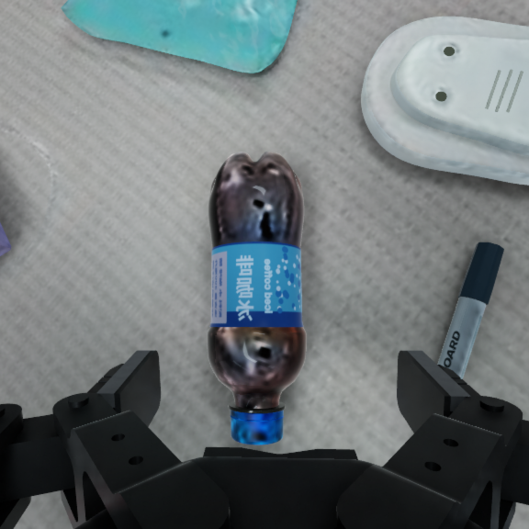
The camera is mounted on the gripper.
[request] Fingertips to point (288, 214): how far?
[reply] roughly 4 inches
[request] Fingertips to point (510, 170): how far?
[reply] roughly 8 inches
